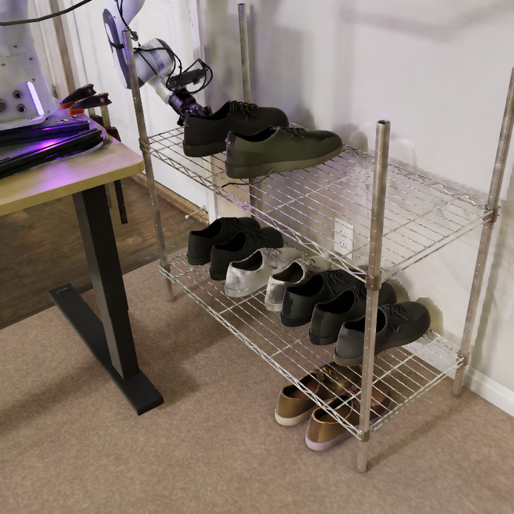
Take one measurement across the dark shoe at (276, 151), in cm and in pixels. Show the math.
Physical span ≈ 31.2 cm
Opposite edges: (224, 160), (341, 141)
Span in pixels = √((341 − 224)² + (160 − 141)²) = 119 px
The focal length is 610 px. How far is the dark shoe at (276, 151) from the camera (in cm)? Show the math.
Depth = focal length × physical span ÷ span in pixels = 610 × 31.2 ÷ 119 = 159.9 cm
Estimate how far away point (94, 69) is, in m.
2.777
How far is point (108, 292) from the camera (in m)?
1.530
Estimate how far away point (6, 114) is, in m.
1.335
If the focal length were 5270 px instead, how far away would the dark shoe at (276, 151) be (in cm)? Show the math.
Depth = focal length × physical span ÷ span in pixels = 5270 × 31.2 ÷ 119 = 1381.7 cm
